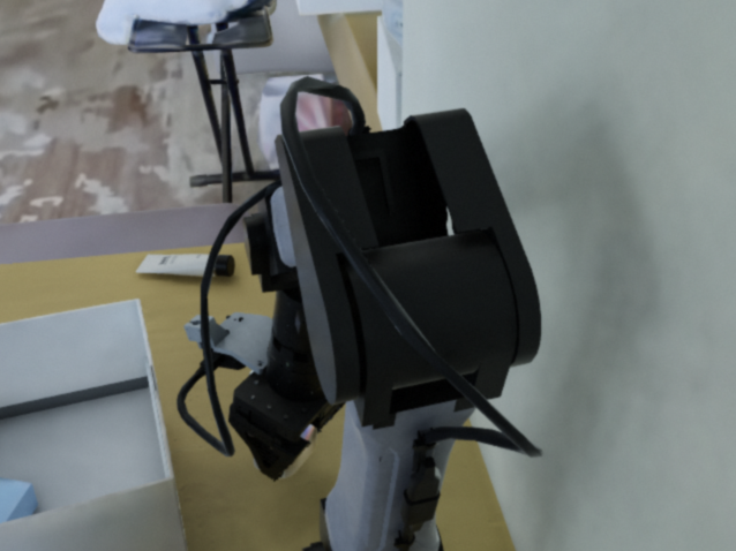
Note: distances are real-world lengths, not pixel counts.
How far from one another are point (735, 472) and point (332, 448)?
0.507 metres

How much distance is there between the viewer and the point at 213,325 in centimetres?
74.7

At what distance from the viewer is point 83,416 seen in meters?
0.821

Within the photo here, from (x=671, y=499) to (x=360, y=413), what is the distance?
0.167 metres

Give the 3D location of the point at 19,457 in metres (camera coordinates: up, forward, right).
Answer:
(-0.156, 0.783, -0.301)

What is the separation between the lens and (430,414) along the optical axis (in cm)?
41.8

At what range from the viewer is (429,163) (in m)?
0.435

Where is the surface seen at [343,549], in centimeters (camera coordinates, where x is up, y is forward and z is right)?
(-16.1, 54.3, -1.5)

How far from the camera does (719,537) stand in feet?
1.330

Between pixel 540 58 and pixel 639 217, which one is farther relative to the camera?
pixel 540 58

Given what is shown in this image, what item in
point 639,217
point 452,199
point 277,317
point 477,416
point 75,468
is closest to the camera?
point 452,199

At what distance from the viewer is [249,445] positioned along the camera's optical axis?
758 millimetres

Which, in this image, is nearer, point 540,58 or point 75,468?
point 540,58

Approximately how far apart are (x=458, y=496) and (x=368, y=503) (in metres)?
0.340

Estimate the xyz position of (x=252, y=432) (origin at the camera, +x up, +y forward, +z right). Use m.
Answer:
(-0.125, 0.726, -0.093)

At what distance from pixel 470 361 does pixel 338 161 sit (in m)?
0.104

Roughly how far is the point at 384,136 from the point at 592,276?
164mm

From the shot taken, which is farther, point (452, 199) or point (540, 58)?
point (540, 58)

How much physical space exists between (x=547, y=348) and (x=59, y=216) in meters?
2.224

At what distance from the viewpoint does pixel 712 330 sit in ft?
1.273

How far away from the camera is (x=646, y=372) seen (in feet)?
1.510

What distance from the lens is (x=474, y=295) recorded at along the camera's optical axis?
374 mm

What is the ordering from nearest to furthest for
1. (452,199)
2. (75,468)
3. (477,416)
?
1. (452,199)
2. (75,468)
3. (477,416)
